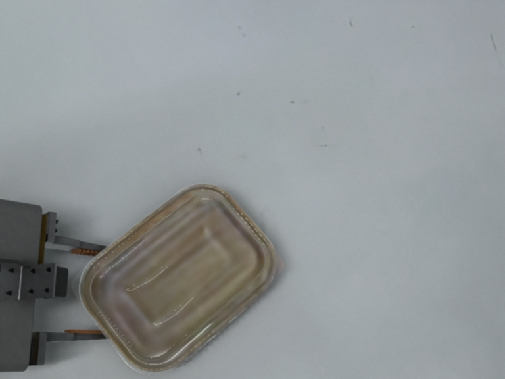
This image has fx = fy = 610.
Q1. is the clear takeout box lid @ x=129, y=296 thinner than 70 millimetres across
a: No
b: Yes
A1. a

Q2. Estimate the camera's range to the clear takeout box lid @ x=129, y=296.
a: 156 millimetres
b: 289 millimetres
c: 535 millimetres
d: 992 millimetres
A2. c

